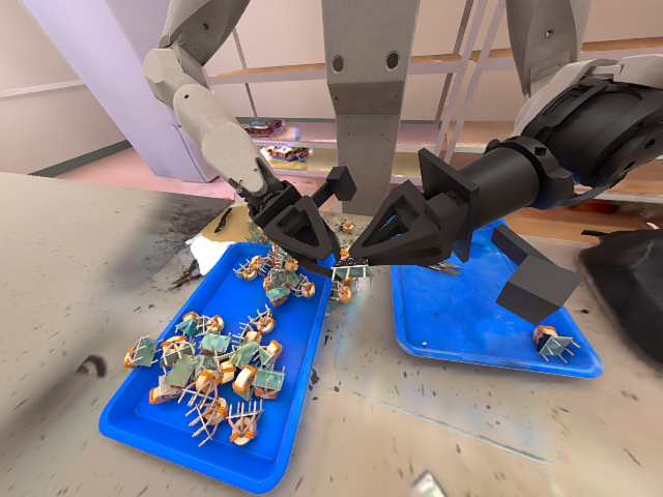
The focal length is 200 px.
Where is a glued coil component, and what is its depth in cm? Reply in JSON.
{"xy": [346, 262], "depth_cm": 19.0}
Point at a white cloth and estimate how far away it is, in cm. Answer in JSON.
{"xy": [209, 252], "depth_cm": 44.8}
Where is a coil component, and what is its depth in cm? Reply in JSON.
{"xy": [142, 353], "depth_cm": 27.6}
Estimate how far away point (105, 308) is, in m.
0.390
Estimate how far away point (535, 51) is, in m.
0.399
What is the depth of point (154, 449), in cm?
22.0
